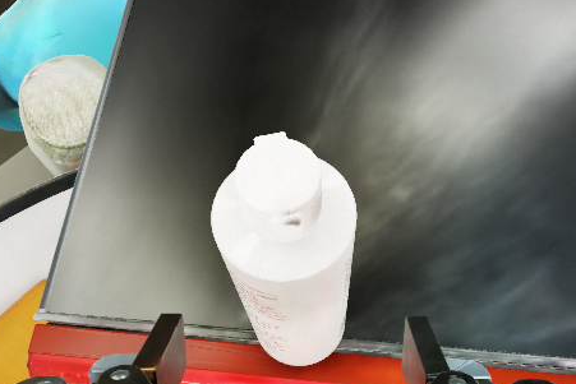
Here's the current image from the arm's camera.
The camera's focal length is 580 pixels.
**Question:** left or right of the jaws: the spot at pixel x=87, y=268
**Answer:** Left

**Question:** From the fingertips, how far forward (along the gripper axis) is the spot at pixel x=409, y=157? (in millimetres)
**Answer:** 179 mm

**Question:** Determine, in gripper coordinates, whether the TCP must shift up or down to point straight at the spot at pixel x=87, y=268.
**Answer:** Down

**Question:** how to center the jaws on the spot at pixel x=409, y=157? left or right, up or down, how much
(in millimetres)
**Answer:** Right 67 mm, up 29 mm

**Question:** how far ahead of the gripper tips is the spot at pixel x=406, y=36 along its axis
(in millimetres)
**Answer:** 247 mm

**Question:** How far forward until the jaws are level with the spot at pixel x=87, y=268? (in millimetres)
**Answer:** 132 mm

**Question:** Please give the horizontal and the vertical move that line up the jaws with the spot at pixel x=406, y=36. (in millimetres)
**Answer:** Right 72 mm, up 102 mm

